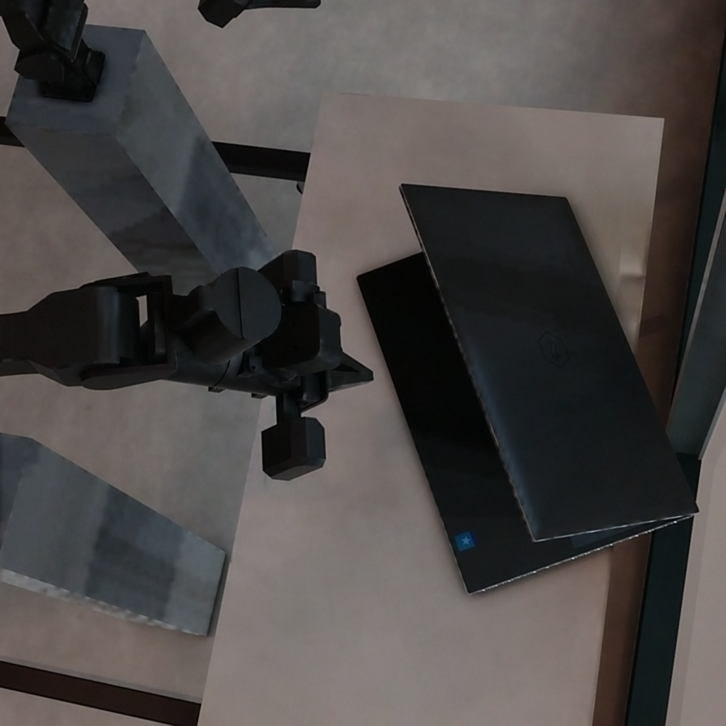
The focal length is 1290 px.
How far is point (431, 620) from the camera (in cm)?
133.6
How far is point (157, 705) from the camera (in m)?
1.964
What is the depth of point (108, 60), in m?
1.516
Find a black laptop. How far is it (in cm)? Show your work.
Pixel: (484, 302)
Edge pixels: (453, 187), (584, 554)
Size in the image = √((584 - 453)² + (554 - 187)²) = 390 px
Real size ≈ 39.6 cm
Depth = focal length · real size / size in the image = 1290 · 39.6 / 390 = 131.0 cm
